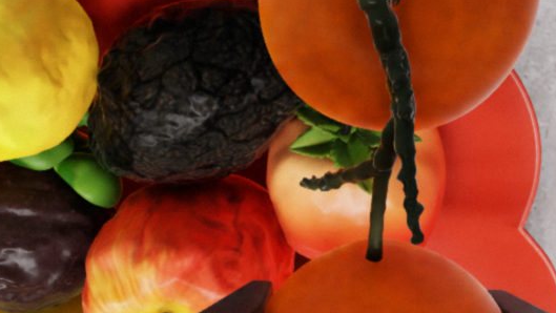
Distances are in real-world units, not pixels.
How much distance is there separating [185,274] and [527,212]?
0.355ft

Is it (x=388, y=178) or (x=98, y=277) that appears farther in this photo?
(x=98, y=277)

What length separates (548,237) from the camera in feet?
0.745

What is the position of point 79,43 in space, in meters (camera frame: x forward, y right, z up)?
(0.154, -0.055, 0.031)

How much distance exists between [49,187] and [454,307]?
0.449 feet

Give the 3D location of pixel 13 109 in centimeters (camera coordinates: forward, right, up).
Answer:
(14.1, -6.7, 1.2)

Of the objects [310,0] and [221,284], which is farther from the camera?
[221,284]

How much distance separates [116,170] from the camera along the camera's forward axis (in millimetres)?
174

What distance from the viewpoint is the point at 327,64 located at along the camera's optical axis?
3.04 inches

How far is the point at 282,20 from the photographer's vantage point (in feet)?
0.258

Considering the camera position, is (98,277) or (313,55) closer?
(313,55)

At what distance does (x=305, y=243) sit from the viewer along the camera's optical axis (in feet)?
0.582

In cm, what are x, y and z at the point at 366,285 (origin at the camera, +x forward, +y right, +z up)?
(8.6, 1.4, -2.0)

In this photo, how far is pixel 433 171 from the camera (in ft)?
0.555

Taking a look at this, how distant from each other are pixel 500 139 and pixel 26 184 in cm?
15.2

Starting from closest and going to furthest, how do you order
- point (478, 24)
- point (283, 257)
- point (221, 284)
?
point (478, 24)
point (221, 284)
point (283, 257)

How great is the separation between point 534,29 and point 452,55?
0.160 metres

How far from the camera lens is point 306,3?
7.5 cm

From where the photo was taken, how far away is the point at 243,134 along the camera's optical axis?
165mm

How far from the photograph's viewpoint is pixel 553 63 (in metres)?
0.213

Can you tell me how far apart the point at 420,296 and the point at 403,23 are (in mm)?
41

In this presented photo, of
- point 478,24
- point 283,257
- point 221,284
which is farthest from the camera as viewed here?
point 283,257

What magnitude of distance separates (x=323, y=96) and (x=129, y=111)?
0.297 feet
